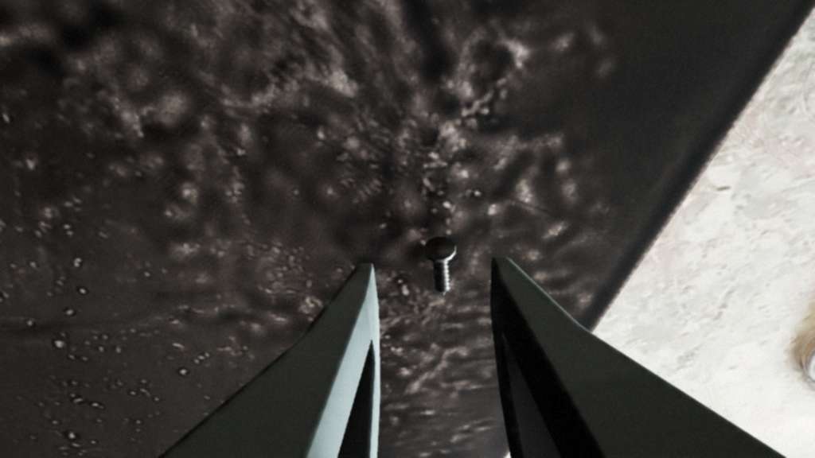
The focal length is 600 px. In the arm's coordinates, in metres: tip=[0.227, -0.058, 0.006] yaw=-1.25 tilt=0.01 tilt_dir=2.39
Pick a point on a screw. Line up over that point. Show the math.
Screw: at (436, 250)
Going straight down, the gripper lands at: (432, 260)
Error right in the image ≈ 0.001 m
Error up in the image ≈ 0.002 m
Image right, in the arm's axes = (cos(yaw), sin(yaw)) = (cos(-1.25), sin(-1.25)) = (0.315, -0.949)
Image up, in the arm's axes = (-sin(yaw), cos(yaw)) = (0.949, 0.315)
Move = error right · image right + error up · image up = 0.001 · (0.315, -0.949) + 0.002 · (0.949, 0.315) = (0.002, 0.000) m
Target = tip + move = (0.227, -0.058) + (0.002, 0.000) = (0.229, -0.058) m
Distance to move = √(0.002² + 0.000²) = 0.002 m
Lined up to begin with (within 0.02 m)? 0.002 < 0.02, so yes
